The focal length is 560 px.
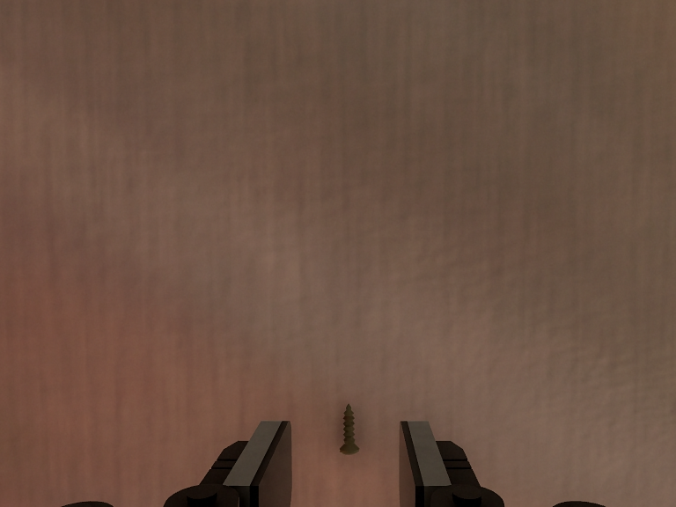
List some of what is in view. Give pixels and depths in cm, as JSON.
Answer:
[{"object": "screw", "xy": [349, 442], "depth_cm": 16.9}]

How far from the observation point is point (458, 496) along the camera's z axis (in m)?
0.09

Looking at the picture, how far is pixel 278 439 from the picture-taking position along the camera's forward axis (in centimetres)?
12.3

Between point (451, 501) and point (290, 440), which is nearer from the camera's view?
point (451, 501)

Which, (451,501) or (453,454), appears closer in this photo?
(451,501)

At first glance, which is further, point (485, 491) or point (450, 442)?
point (450, 442)

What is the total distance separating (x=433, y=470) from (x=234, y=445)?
0.05 meters

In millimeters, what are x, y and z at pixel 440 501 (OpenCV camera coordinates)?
(17, 41, 92)

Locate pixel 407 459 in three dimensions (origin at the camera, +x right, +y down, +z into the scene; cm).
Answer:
(1.4, 4.3, 11.6)

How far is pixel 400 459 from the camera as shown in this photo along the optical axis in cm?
13.5

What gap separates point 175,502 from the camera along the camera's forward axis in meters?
0.09

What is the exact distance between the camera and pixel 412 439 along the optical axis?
0.12 meters

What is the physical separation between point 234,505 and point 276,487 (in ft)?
0.09

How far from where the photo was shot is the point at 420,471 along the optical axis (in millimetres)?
106

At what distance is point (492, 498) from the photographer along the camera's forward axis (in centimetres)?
9.3

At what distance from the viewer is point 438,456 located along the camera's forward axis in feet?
0.37

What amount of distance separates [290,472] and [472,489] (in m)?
0.06
